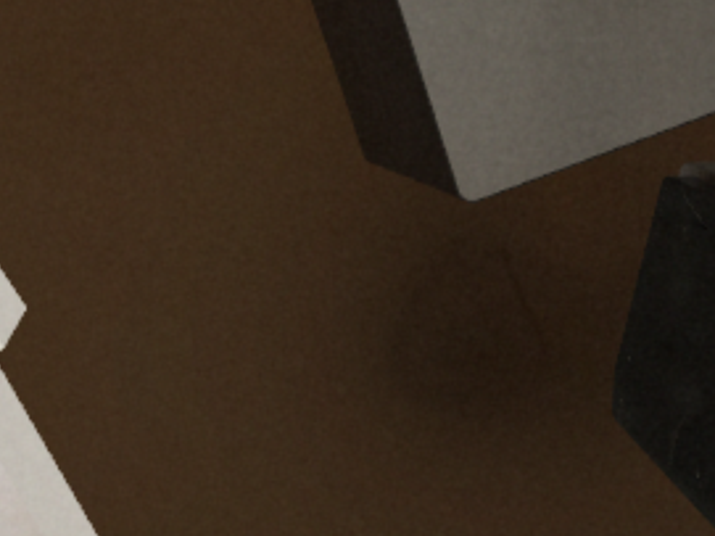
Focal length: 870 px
The point at (x=404, y=51) appears at a camera distance of 0.60 meters.
The camera sees the point at (x=589, y=109) at a depth of 0.62 meters.
The range from the camera to the point at (x=692, y=207) is 0.08 meters.
The camera's distance to the point at (x=526, y=48) comes out to 0.60 meters.
The camera's distance to the point at (x=389, y=72) comes out to 0.66 meters.
